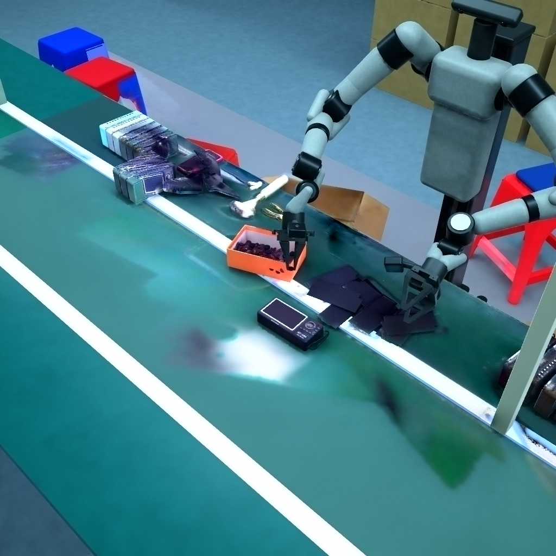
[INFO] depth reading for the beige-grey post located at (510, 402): 1.3 m.
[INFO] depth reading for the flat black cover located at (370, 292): 1.7 m.
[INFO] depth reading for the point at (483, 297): 2.4 m.
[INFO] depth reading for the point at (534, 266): 2.8 m.
